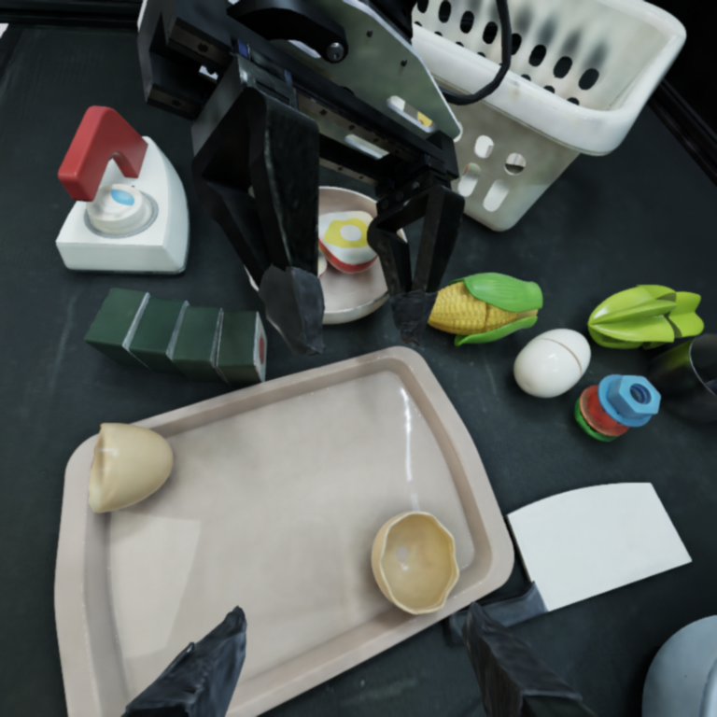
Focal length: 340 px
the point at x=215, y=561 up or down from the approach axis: down
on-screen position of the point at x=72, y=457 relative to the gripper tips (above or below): above
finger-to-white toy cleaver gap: 17.4 centimetres
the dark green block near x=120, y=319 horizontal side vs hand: left
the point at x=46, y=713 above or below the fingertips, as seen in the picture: below
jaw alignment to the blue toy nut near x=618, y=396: right: 15.6 centimetres, up: 2.1 centimetres
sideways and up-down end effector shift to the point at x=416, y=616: right: 2.9 centimetres, down: 7.0 centimetres
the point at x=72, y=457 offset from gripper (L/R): left: 15.5 centimetres
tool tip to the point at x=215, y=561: 11.2 centimetres
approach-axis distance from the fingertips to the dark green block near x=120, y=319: 11.7 centimetres
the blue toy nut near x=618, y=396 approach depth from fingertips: 11.4 centimetres
